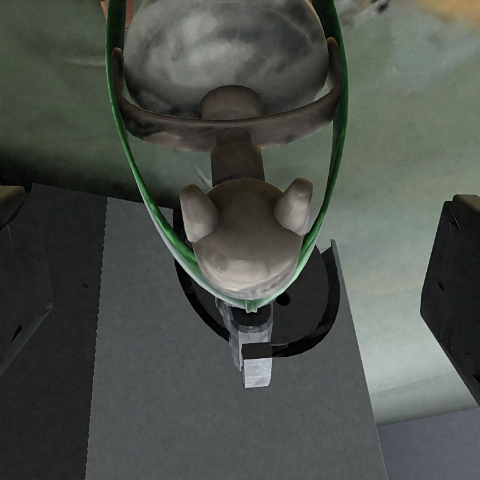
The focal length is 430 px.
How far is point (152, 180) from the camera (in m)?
0.480
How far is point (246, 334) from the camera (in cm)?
16.6
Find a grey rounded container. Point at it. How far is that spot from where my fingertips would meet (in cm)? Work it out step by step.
Where the fingertips would meet: pixel (236, 255), depth ≈ 8.1 cm
Grey rounded container: pixel (284, 52), depth ≈ 18.6 cm
Ahead = object depth - fingertip depth = 18.6 - 8.1 = 10.5 cm
Right of the fingertips ≈ 2.0 cm
Down from the fingertips ≈ -8.5 cm
Straight-line distance = sqrt(ahead^2 + right^2 + down^2) = sqrt(10.5^2 + 2.0^2 + (-8.5)^2) = 13.7 cm
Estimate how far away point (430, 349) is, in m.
1.354
